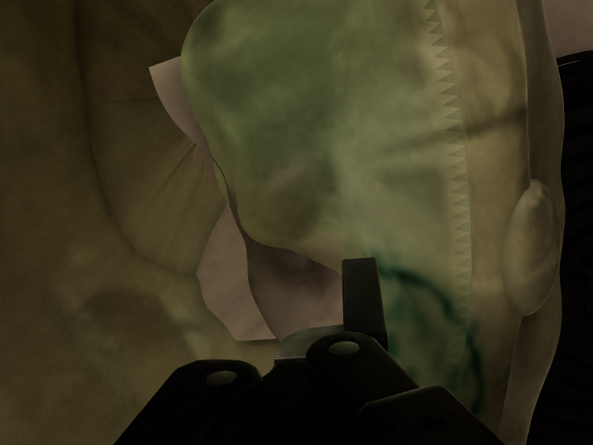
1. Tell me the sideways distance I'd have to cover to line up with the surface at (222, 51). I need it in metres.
Should be 0.064 m to the left.
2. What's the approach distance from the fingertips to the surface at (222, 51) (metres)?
It's 0.054 m.
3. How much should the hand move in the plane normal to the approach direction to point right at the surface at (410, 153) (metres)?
Move 0.018 m to the left and 0.026 m up to align with the surface at (410, 153).
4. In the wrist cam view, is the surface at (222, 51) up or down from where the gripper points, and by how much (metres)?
Move 0.043 m up.
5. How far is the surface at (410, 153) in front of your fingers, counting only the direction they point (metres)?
0.011 m more.
